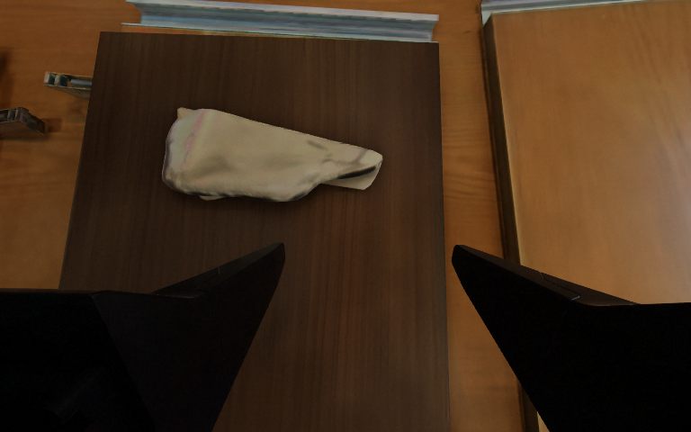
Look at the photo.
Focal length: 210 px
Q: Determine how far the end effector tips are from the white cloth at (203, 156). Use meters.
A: 0.172 meters
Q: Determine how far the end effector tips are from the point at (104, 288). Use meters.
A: 0.260 meters
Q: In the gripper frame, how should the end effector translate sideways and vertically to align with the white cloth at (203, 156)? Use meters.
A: 0.138 meters left and 0.043 meters up
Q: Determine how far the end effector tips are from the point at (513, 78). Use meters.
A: 0.266 meters
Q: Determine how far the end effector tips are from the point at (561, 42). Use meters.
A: 0.327 meters
